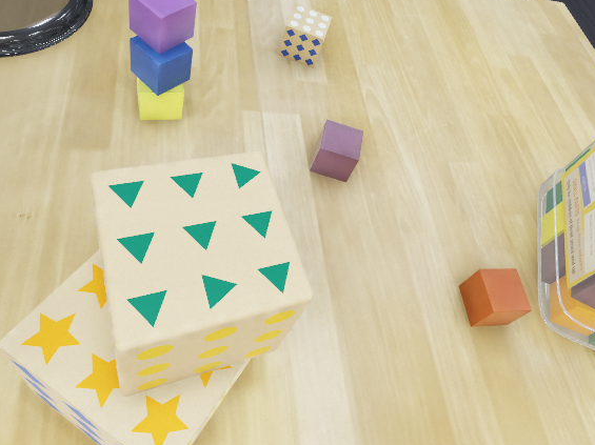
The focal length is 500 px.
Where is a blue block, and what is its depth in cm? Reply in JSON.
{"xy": [160, 76], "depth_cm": 28.2}
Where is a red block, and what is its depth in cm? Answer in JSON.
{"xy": [496, 307], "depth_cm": 27.3}
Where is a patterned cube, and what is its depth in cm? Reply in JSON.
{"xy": [68, 342], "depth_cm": 16.7}
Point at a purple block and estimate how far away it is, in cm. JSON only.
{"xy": [170, 26], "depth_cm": 27.0}
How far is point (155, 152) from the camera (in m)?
0.30
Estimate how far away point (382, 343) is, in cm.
27.0
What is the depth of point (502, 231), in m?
0.34
